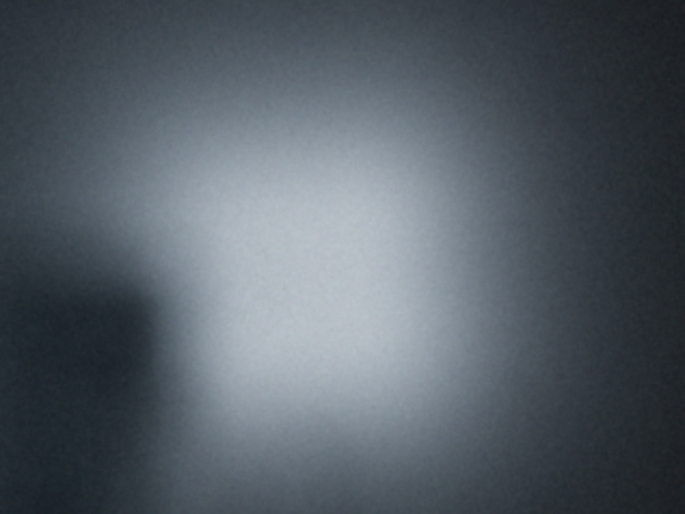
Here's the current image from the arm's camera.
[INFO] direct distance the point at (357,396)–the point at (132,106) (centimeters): 9
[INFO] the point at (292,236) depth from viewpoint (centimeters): 23
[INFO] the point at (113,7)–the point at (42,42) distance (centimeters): 2
